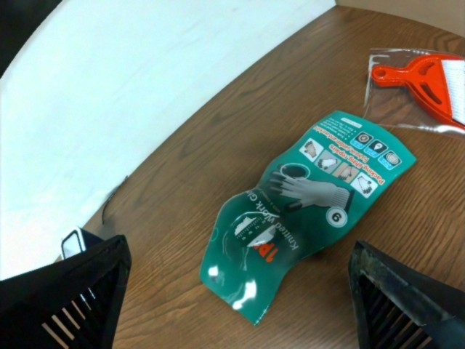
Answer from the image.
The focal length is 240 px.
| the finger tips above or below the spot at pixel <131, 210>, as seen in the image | Below. |
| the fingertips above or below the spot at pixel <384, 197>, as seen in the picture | Below. |
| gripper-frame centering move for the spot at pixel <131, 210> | Left: 8.7 in, then down: 7.5 in. |
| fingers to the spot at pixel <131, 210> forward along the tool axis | 11.6 in. |
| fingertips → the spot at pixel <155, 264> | 11.8 in. |
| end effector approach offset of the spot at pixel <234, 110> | 15.1 in. |
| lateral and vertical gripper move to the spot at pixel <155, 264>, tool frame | Left: 5.2 in, then down: 8.1 in. |
